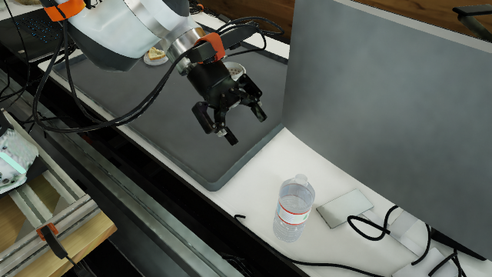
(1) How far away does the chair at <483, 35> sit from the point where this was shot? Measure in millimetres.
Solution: Estimated at 1492 mm.
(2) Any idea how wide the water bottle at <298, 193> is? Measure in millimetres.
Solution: Approximately 62 mm.
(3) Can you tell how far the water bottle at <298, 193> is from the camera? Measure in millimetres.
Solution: The water bottle at <298, 193> sits about 485 mm away.
